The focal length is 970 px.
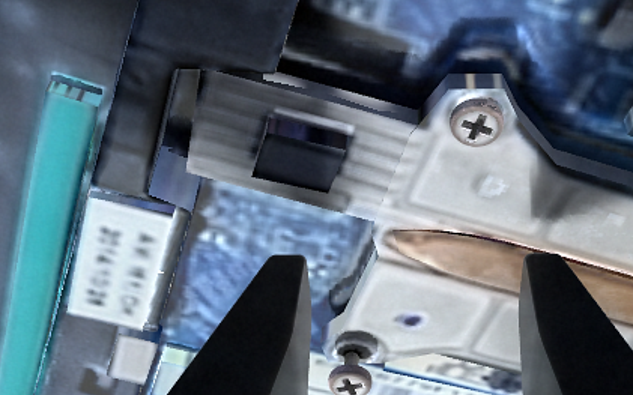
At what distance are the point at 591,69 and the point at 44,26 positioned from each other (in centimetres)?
6.4

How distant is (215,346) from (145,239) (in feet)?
0.096

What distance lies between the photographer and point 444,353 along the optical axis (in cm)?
13.9

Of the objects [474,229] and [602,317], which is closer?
[602,317]

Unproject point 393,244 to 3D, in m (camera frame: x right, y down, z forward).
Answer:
(0.010, 0.006, 0.125)

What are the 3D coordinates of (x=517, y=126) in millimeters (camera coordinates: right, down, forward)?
(23, -8, 111)

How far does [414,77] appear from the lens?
117mm

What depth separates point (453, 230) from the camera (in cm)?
12.2

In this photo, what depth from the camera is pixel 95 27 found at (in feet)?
0.383

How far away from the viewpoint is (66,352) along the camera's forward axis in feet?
0.459

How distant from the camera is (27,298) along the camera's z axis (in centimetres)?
14.4

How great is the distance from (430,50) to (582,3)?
1.8 centimetres

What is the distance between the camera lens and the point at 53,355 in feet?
0.461

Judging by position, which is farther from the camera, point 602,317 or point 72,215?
point 72,215

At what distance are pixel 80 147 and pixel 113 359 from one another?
1.23 inches

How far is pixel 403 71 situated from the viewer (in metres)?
0.117

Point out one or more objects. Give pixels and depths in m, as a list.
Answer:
- screw [468,129]: 0.110 m
